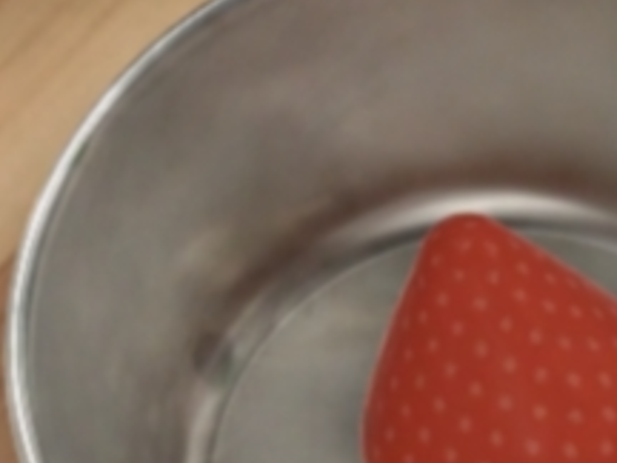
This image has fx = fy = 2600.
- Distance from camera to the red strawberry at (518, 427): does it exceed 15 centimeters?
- yep
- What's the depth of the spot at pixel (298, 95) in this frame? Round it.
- approx. 36 centimeters
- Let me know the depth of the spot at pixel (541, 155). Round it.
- approx. 37 centimeters
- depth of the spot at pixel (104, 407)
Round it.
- approx. 35 centimeters
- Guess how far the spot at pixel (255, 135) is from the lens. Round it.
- approx. 36 centimeters
